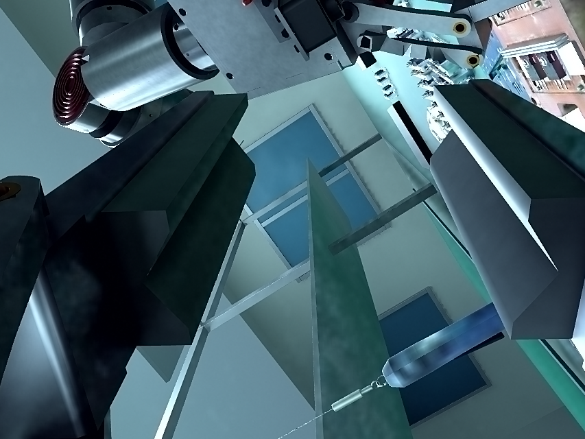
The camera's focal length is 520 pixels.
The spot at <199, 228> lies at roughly eight centimetres from the camera.
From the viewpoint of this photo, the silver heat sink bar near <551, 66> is thirty-two centimetres away.
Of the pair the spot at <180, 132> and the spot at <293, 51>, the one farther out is the spot at <293, 51>.
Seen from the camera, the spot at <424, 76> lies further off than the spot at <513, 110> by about seventy-two centimetres.
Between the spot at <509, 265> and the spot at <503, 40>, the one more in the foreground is the spot at <509, 265>.
